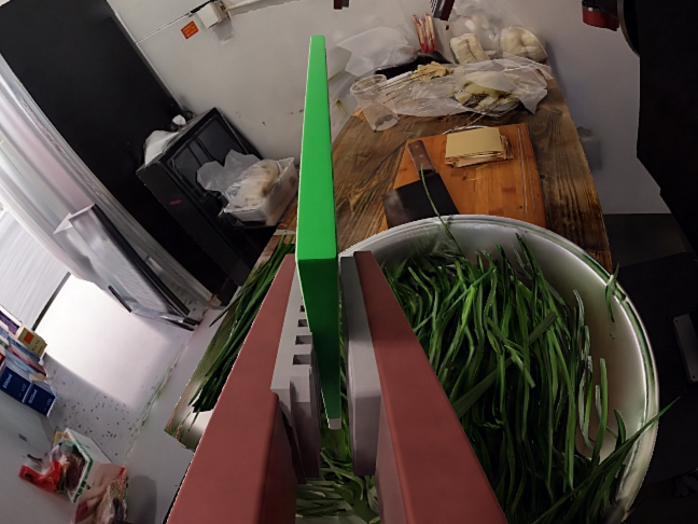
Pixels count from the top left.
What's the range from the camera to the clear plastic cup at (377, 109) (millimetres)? That's 757 mm.
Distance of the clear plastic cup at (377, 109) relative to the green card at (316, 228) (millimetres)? Roughly 815 mm in a straight line.
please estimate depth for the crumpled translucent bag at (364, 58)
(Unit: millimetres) 861 mm.
